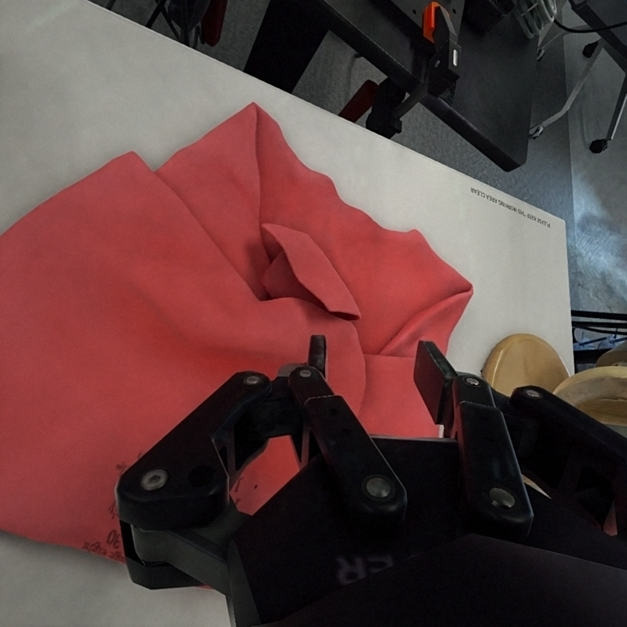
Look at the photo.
**With respect to the gripper, is the spot at pixel [136, 357] located on the left or on the right? Use a full sentence.**
Aligning the TCP with the spot at pixel [136, 357] requires a shift to the left.

**how far sideways is the spot at pixel [133, 81] from the tool tip
Use inches. Use a full sentence.**
With respect to the gripper tips, the lateral displacement of the spot at pixel [133, 81] is 6.3 inches left.

**Would the gripper still be short of the spot at pixel [133, 81] after advancing 3.8 inches in the direction it points? Yes or no?**
Yes.

**How far into the scene is the spot at pixel [136, 357], counting from the camera (inches)? Use a full sentence.**
In camera coordinates, the spot at pixel [136, 357] has a depth of 8.5 inches.

**How far do the arm's fingertips sit from the spot at pixel [362, 86] (inches)? Use a full sentence.**
The gap from the gripper tips to the spot at pixel [362, 86] is around 17.3 inches.

